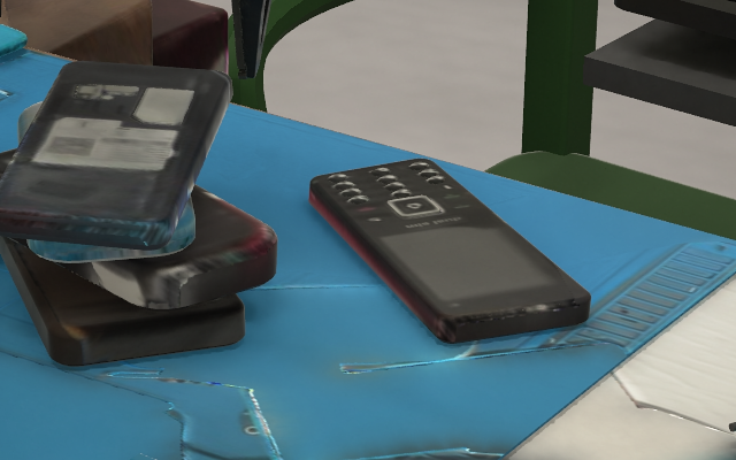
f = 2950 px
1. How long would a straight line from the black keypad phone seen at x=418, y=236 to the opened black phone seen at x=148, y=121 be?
About 4.0 in.
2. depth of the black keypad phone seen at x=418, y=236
About 40.4 in.
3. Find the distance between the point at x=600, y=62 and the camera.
About 46.1 in.
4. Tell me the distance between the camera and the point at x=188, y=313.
About 37.8 in.
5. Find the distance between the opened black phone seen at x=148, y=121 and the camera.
About 39.6 in.
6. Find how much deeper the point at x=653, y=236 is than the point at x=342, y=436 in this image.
About 5.5 in.
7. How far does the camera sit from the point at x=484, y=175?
About 43.4 in.
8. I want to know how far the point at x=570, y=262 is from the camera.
About 40.8 in.
